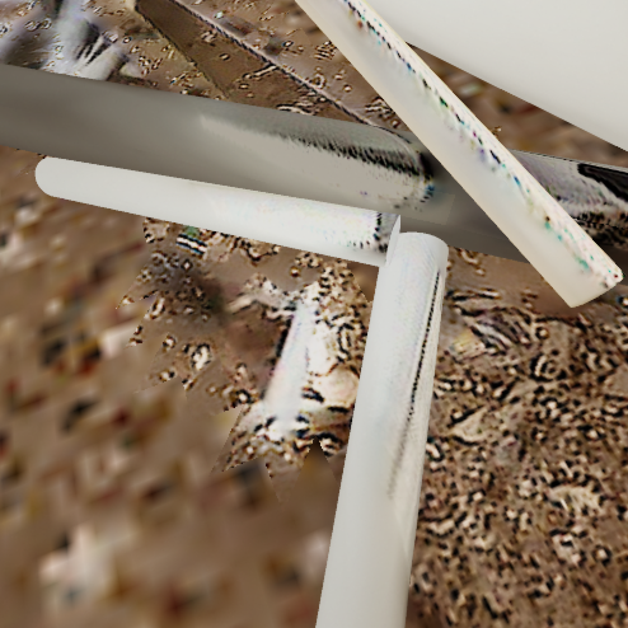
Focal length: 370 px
Operator: what depth is the long thin pipe at (511,198) at
Answer in mm.
Robot: 138
Operator: How far away does the spot at (476,155) sit from the point where this was shot in mm?
Robot: 141
Operator: Tell me how far into the scene the thin white cylinder at (141,195) sits, measured from the camera. Answer in mm.
Robot: 192
